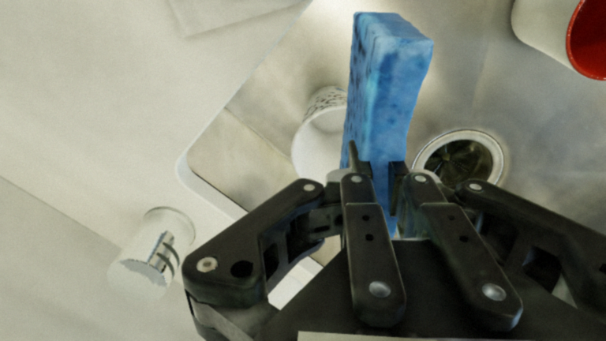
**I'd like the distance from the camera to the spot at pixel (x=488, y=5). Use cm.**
Somewhere near 33.6 centimetres.

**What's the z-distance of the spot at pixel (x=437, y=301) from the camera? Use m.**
It's roughly 0.080 metres from the lens.

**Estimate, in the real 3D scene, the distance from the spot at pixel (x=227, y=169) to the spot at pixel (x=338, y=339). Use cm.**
The distance is about 25.2 centimetres.

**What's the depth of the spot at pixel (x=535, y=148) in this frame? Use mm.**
It's about 413 millimetres away.

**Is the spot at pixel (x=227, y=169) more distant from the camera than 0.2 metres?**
yes

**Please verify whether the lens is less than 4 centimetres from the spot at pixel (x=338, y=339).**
no

